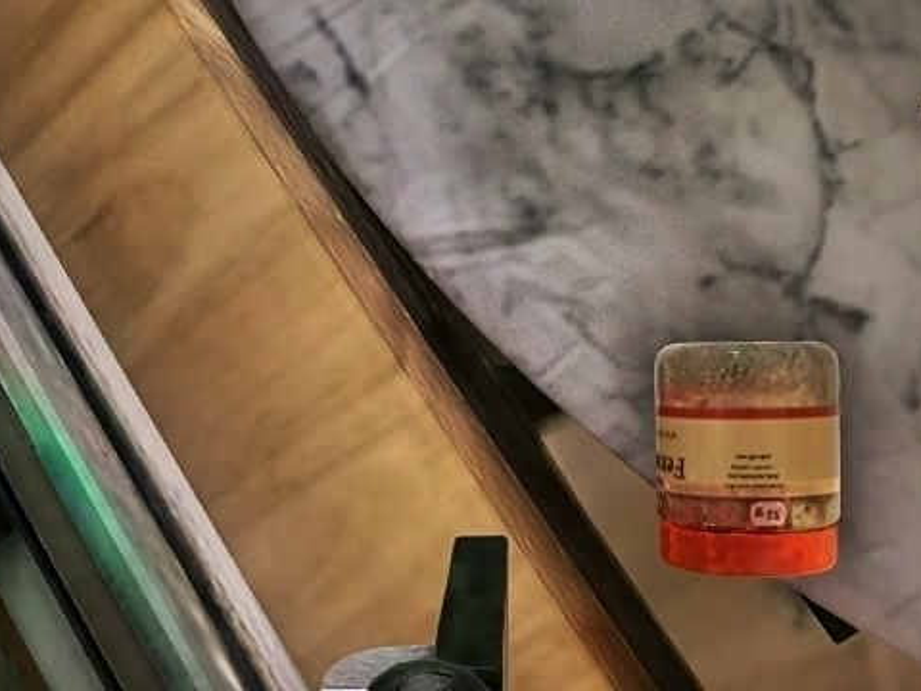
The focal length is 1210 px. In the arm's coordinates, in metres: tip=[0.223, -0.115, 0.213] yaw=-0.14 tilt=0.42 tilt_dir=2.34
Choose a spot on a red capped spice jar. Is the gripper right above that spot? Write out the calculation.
Red capped spice jar: at (770, 455)
Spot straight below the gripper: (821, 495)
Error right in the image ≈ -0.010 m
Error up in the image ≈ 0.010 m
Image right, in the arm's axes = (cos(yaw), sin(yaw)) = (cos(-0.14), sin(-0.14)) = (0.990, -0.140)
Image up, in the arm's axes = (-sin(yaw), cos(yaw)) = (0.140, 0.990)
Move = error right × image right + error up × image up = -0.010 × (0.990, -0.140) + 0.010 × (0.140, 0.990) = (-0.009, 0.011) m
Goal = tip + move = (0.223, -0.115) + (-0.009, 0.011) = (0.214, -0.104) m
Distance to move = √((-0.009)² + 0.011²) = 0.014 m
Lined up (within 0.02 m)? 0.014 < 0.02, so yes
